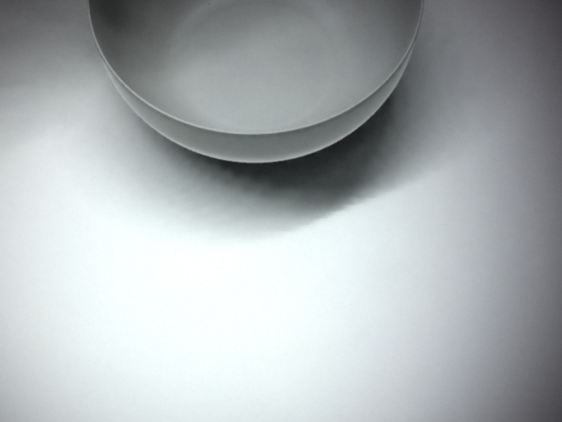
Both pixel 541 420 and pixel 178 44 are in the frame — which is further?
pixel 178 44

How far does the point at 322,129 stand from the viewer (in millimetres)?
1335

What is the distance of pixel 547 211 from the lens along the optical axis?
1.377 m

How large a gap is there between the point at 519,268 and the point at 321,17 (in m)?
0.181

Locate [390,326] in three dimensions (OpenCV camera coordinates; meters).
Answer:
(0.054, 0.057, 1.343)

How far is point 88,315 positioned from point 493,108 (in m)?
0.239

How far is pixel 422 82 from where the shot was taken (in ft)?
4.660

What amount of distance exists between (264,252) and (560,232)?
5.88 inches

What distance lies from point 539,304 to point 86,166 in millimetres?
244

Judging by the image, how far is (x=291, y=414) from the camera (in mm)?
1319

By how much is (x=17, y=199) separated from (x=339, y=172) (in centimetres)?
16.5

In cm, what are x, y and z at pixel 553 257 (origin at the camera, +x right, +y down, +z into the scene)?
(13.7, 2.3, 136.3)

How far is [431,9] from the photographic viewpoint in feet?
4.742

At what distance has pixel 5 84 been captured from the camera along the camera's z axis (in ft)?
4.677

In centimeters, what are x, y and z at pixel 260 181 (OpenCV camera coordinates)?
(-1.1, -1.5, 139.0)

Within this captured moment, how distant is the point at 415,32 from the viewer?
1.354 m

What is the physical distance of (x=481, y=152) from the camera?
4.582 ft

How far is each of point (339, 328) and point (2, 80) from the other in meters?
0.232

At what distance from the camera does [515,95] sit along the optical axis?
1.415 metres

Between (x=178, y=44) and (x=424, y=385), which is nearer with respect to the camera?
(x=424, y=385)
